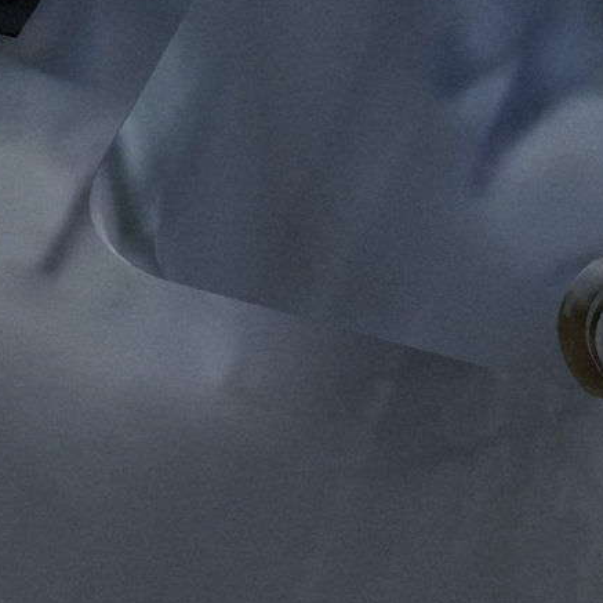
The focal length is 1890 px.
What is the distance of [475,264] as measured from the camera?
2.897 ft

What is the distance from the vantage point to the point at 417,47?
95.8 cm

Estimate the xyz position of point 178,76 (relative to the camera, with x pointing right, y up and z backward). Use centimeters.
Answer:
(-4.6, 8.5, -71.2)

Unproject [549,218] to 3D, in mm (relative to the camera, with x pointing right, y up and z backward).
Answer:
(119, 40, -898)

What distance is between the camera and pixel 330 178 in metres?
0.902

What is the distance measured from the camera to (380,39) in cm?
94.2

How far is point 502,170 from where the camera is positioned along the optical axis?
3.010ft

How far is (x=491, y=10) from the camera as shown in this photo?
968mm

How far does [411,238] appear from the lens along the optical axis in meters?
0.894

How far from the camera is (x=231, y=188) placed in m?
0.790

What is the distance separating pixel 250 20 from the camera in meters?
0.766
